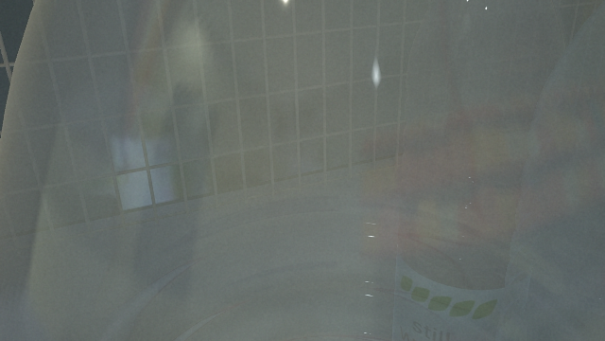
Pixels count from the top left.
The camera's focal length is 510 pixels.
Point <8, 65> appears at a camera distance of 42 cm.
